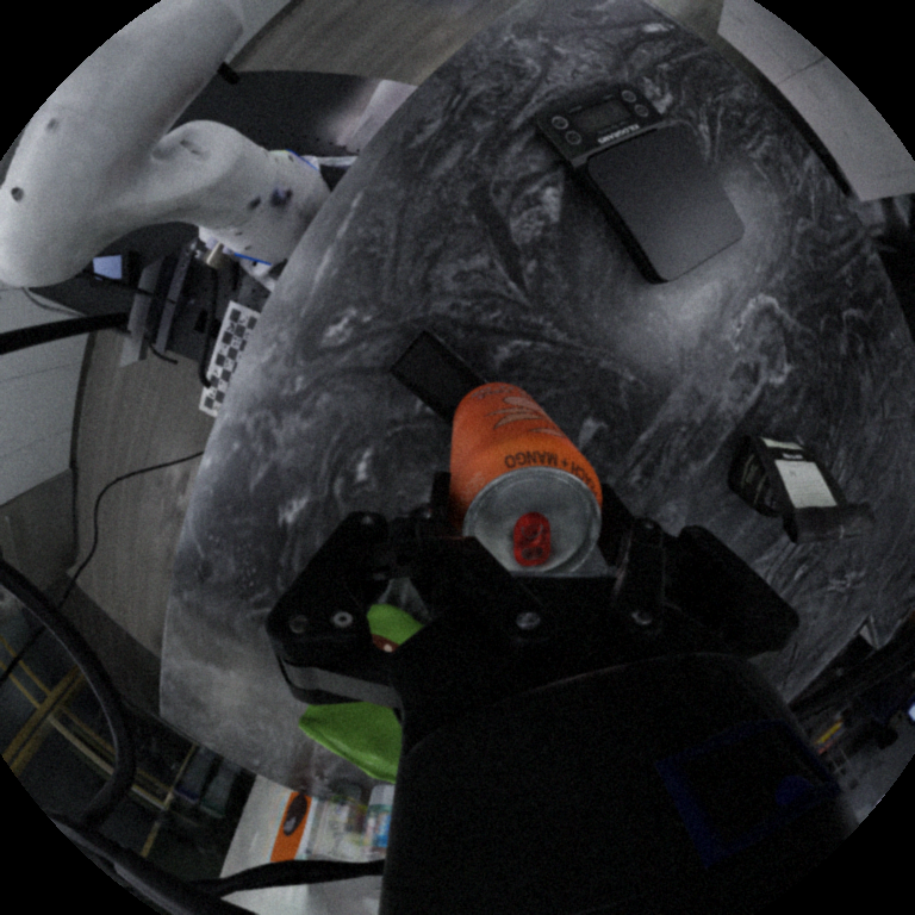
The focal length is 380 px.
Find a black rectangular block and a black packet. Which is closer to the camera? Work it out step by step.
Black rectangular block: pixel (449, 374), depth ≈ 29.2 cm
Black packet: pixel (802, 500), depth ≈ 25.5 cm
Compare the depths: 25.5 < 29.2
Answer: black packet
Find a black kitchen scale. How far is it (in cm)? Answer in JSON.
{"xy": [645, 162], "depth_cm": 22.6}
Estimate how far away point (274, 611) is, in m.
0.07
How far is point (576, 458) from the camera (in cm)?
14.0
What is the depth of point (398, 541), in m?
0.12
